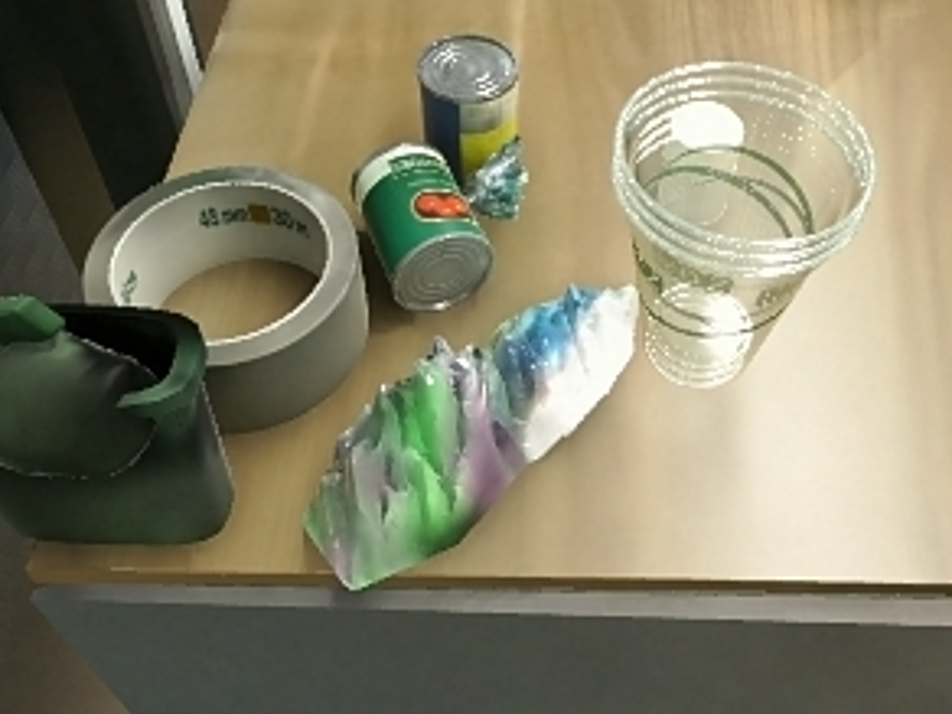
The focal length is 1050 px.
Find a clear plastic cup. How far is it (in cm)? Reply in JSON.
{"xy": [741, 171], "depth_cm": 43.5}
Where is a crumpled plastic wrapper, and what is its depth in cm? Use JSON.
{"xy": [454, 448], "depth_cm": 39.4}
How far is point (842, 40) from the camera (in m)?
0.626
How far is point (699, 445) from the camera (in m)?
0.439
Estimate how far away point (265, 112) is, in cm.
54.6
